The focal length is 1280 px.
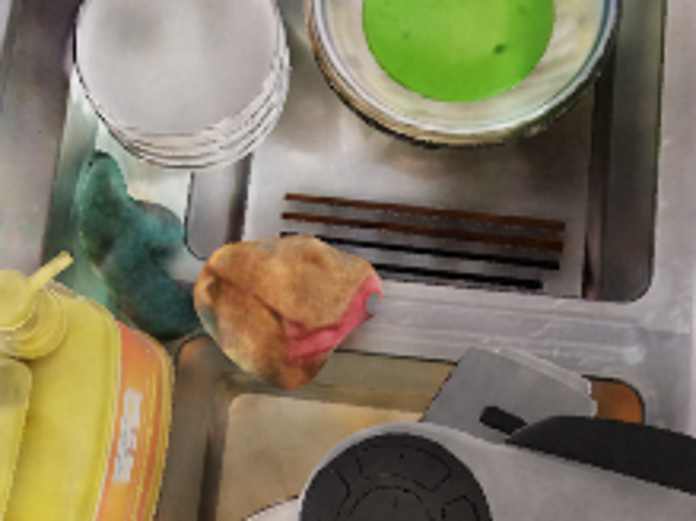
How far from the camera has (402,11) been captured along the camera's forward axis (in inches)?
42.05

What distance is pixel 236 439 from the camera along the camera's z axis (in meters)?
1.049

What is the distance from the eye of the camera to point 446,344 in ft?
2.889

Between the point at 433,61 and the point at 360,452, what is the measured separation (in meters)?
0.647

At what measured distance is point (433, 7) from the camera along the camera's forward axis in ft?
3.511

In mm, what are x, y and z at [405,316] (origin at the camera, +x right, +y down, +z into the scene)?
(37, 37, 885)

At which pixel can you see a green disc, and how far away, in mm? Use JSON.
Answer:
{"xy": [424, 7], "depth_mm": 1070}

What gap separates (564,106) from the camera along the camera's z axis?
994mm

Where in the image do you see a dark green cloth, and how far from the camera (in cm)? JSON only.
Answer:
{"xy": [170, 316], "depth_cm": 87.9}

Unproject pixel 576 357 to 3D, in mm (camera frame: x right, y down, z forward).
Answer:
(148, 63, 878)

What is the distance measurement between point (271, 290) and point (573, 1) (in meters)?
0.367

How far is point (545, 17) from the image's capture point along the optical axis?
3.461ft

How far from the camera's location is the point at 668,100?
0.913 meters

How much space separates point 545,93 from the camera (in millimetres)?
1011

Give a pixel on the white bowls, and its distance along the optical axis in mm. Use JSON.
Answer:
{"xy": [150, 27], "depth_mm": 856}
